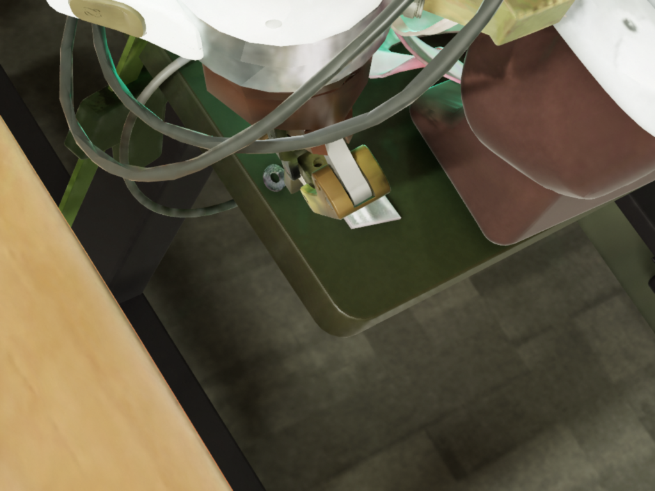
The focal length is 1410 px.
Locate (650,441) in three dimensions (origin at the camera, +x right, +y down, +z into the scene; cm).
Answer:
(39.2, 23.8, 170.8)

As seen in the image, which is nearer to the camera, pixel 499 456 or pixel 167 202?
pixel 167 202

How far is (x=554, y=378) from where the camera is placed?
1700 mm

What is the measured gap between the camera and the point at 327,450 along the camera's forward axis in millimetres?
1536

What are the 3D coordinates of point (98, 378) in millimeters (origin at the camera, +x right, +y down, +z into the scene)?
(-87, 51, 535)

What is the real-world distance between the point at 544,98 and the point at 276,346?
97.0cm

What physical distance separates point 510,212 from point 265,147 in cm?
23.8

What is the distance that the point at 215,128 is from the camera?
28.36 inches

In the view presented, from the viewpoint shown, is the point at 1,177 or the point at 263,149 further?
the point at 1,177

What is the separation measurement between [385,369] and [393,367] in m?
0.011

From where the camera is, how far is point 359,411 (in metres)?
1.575

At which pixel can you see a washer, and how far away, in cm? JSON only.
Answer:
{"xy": [276, 186], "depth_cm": 71.3}

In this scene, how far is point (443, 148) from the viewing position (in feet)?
2.435

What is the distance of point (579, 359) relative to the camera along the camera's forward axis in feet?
5.671

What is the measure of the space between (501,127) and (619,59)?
8.7 centimetres

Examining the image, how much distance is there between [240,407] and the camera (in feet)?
4.994

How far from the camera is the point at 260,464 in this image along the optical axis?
1498 mm
